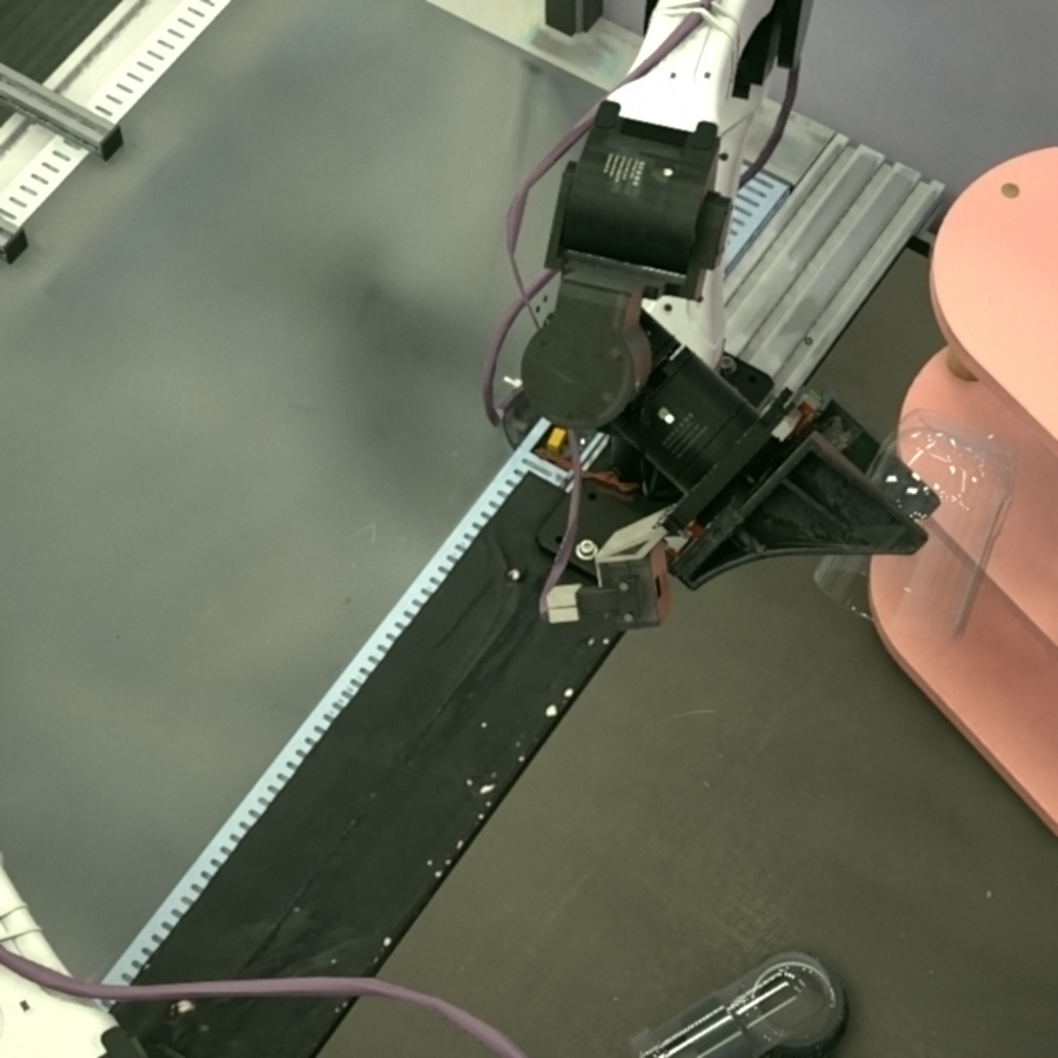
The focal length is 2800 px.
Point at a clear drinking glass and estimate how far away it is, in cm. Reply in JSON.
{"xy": [963, 462], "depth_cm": 140.2}
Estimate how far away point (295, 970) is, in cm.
170.1
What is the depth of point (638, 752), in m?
1.78
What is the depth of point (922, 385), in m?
1.69
